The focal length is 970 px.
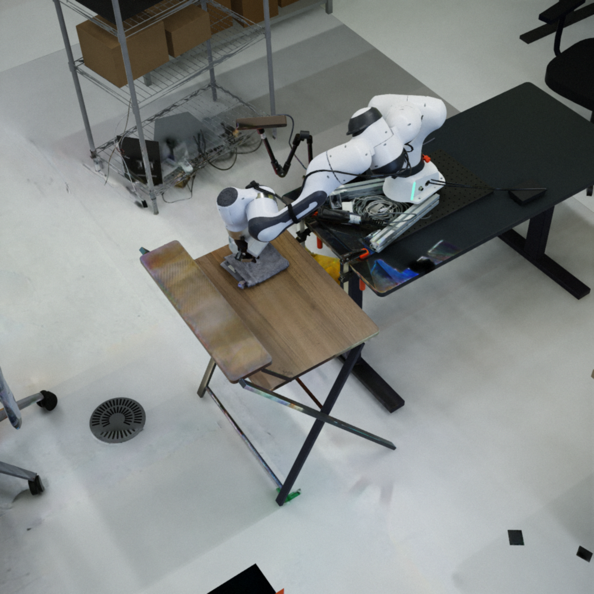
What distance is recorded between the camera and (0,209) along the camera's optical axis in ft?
15.27

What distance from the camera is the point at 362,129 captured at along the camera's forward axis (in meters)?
2.85

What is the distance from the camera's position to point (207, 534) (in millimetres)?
3451

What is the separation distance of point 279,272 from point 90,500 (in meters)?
1.11

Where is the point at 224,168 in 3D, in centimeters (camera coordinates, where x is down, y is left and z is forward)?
(-63.5, 35.8, 480.1)

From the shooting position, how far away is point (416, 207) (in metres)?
3.40

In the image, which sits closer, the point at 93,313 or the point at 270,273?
the point at 270,273

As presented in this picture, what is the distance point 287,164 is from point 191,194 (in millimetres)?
1241

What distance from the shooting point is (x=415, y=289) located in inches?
165.68

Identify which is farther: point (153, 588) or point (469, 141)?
point (469, 141)

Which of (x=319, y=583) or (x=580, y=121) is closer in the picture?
(x=319, y=583)

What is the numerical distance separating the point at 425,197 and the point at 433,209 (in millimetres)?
70

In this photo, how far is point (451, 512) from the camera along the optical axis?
11.403 feet

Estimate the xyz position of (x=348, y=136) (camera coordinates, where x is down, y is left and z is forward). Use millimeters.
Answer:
(-815, -262, 4936)

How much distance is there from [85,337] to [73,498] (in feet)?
2.54

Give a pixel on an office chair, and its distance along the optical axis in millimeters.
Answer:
(9, 410), 3263 millimeters

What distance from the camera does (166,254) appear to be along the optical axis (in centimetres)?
322.3

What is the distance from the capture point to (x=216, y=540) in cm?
343.4
